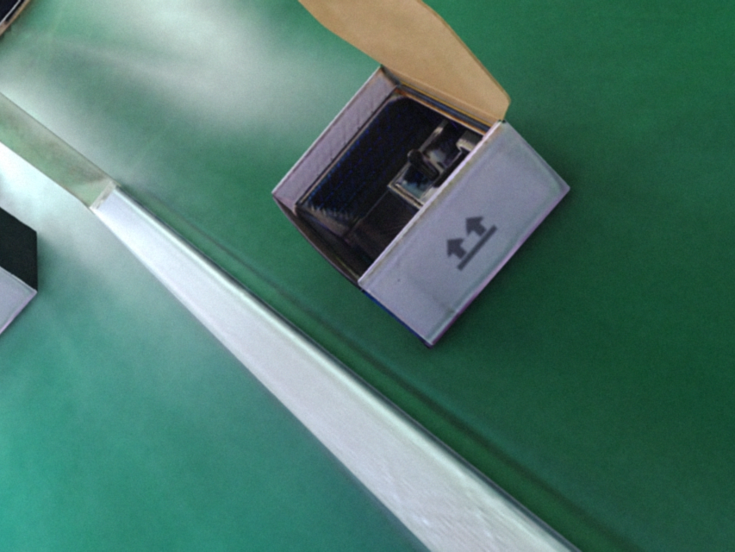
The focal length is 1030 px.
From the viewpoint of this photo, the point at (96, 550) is 67.8 cm away.
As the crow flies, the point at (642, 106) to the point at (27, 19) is 223.7 cm.
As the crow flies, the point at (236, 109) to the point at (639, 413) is 67.7 cm.
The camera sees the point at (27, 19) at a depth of 249.8 cm.
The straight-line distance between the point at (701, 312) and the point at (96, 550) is 43.3 cm.
